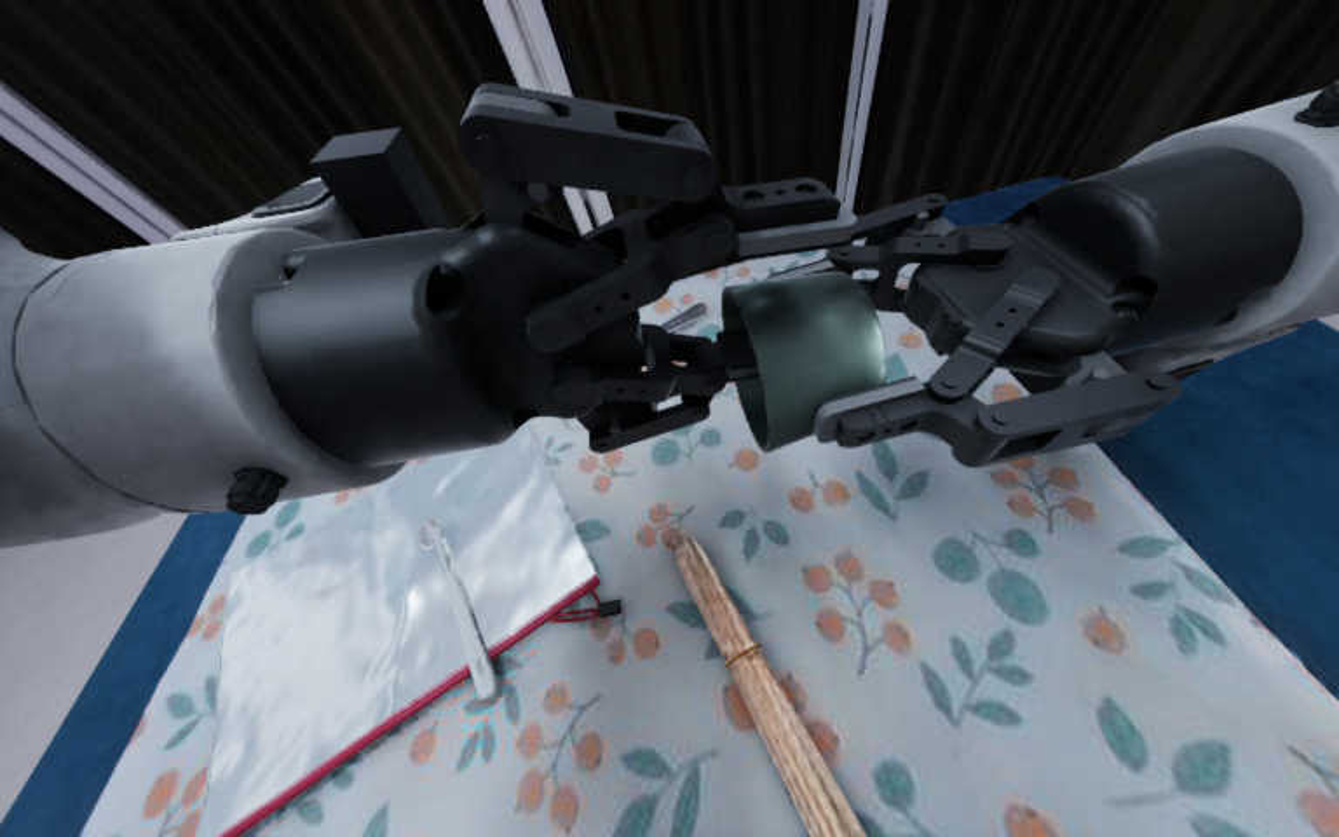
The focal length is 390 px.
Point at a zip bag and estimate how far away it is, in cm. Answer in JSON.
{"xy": [342, 679], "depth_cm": 32.6}
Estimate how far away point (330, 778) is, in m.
0.29
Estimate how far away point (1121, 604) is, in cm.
25.0
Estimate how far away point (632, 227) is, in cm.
12.3
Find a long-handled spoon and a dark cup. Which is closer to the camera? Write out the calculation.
Long-handled spoon: at (426, 537), depth ~ 38.2 cm
Dark cup: at (792, 335), depth ~ 14.4 cm
Depths: 14.4 < 38.2
Closer to the camera: dark cup
